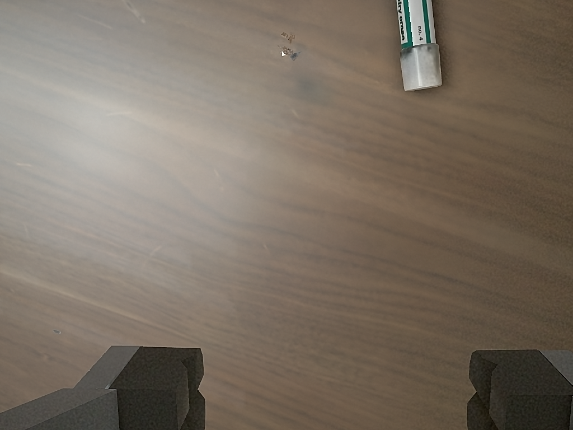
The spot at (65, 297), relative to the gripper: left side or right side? Left.
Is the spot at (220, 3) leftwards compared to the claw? Yes.
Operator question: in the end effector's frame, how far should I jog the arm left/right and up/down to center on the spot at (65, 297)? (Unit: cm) Left by 14.4 centimetres, down by 5.6 centimetres.
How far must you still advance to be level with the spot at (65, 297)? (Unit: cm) 20.0 centimetres.
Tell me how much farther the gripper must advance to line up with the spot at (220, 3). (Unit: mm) 201 millimetres.
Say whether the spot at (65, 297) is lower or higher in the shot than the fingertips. Higher.
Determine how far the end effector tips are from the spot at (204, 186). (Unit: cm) 21.0 centimetres.
